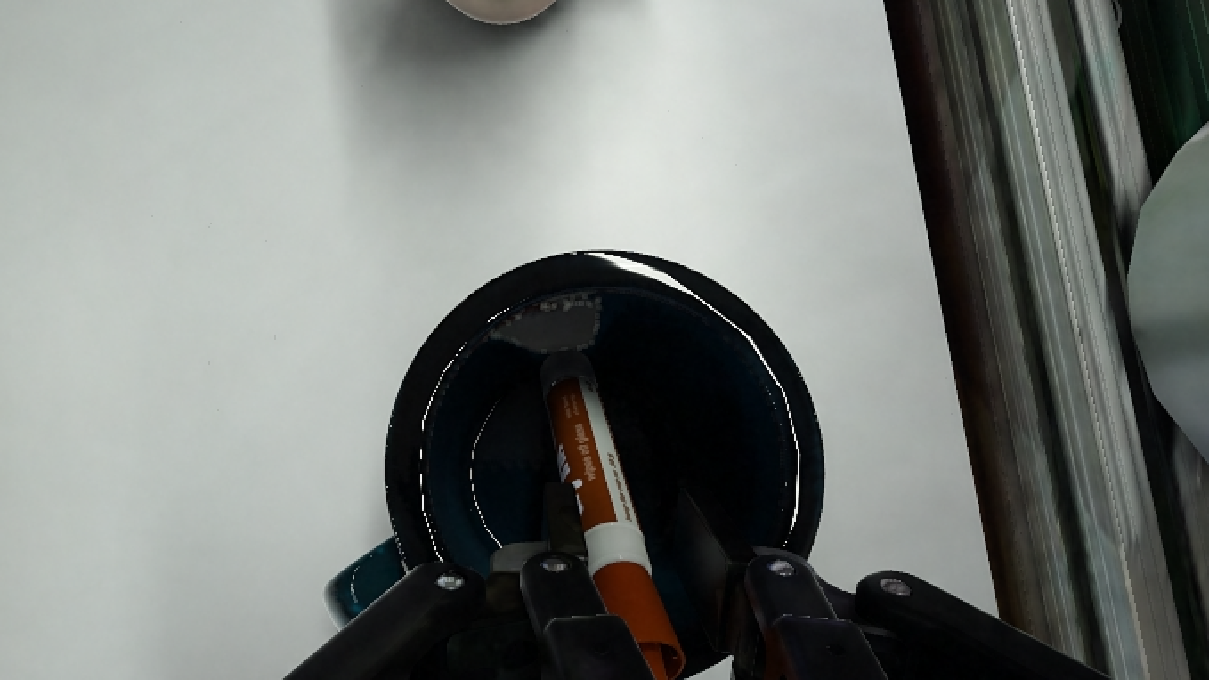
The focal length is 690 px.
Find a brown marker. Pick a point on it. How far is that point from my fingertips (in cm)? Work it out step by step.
Where the fingertips would meet: at (624, 523), depth ~ 17.1 cm
Brown marker: at (602, 495), depth ~ 17.3 cm
Forward = object depth - fingertip depth = 17.3 - 17.1 = 0.2 cm
Right of the fingertips ~ -0.5 cm
Down from the fingertips ~ -0.6 cm
Total distance = sqrt(forward**2 + right**2 + down**2) = sqrt(0.2**2 + (-0.5)**2 + (-0.6)**2) = 0.8 cm
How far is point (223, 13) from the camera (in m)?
0.267
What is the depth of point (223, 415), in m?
0.250
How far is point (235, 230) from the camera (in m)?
0.258
